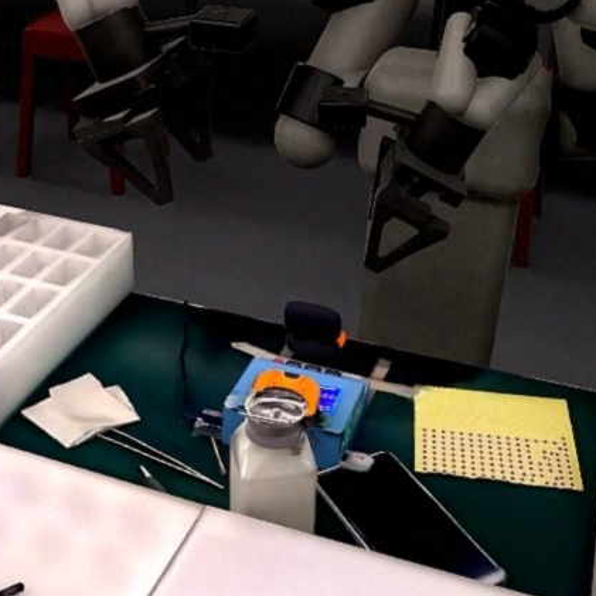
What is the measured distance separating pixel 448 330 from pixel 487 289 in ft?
0.25

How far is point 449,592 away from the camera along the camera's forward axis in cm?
66.8

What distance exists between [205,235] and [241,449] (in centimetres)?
213.5

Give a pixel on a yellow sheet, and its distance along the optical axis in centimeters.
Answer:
(445, 425), 90.7 centimeters

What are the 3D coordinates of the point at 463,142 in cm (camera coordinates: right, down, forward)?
(13.5, -12.7, 83.2)

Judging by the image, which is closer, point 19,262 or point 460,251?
point 19,262

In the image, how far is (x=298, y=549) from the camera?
694 millimetres

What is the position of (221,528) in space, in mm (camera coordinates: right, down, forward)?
(-54, 162, 707)

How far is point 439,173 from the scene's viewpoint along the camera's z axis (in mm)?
841

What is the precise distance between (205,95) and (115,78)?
94 mm

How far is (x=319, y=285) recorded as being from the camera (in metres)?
2.62

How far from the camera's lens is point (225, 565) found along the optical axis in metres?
0.68

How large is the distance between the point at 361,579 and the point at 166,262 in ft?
6.79

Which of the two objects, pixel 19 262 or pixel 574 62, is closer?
pixel 19 262

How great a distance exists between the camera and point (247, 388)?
872 millimetres

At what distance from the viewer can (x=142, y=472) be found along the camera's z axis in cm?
82.1

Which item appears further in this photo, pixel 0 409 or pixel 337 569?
pixel 0 409

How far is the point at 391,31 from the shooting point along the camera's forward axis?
3.759 feet

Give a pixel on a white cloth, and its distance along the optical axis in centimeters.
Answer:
(74, 399), 91.0 centimeters
